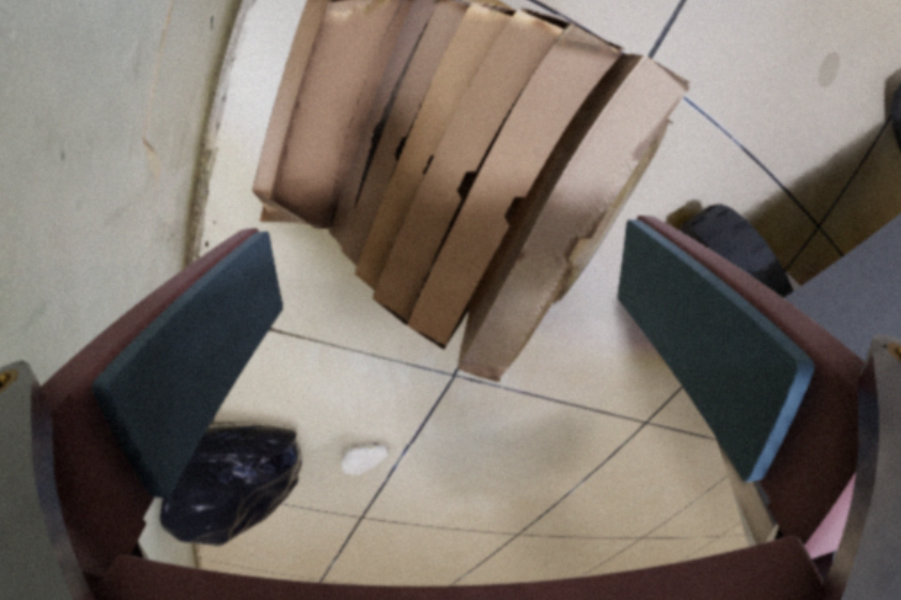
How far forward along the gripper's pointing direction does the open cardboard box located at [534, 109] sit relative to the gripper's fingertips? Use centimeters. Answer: 9.7 cm along the approach axis.
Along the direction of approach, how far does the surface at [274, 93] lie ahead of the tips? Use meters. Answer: I'd say 0.272 m.
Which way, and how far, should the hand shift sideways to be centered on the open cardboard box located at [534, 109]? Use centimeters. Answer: My estimate is 3.8 cm to the right.
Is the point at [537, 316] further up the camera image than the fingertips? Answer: Nope.
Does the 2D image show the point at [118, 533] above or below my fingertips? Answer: The point at [118, 533] appears below the fingertips in the 2D image.
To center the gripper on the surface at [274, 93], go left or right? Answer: For the surface at [274, 93], it's left.
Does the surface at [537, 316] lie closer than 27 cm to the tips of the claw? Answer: yep
